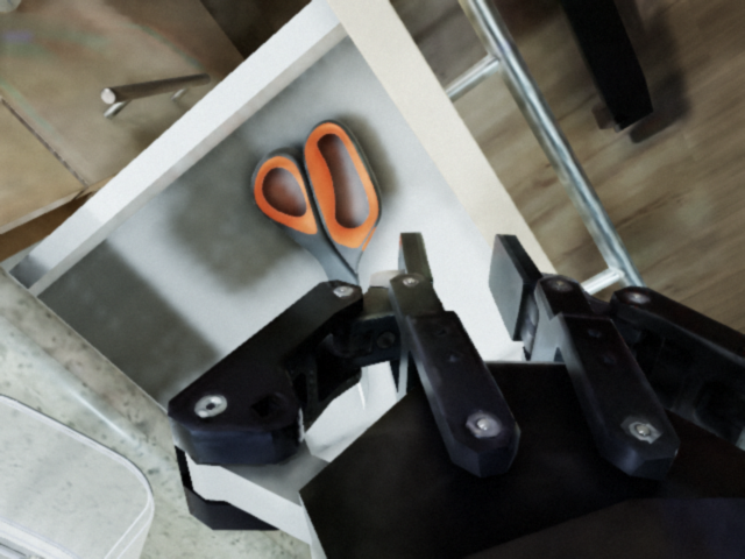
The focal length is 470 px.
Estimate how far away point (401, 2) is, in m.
0.878
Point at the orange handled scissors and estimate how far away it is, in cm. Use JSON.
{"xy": [328, 245], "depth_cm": 29.4}
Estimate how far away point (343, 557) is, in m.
0.066
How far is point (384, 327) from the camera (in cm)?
12.4
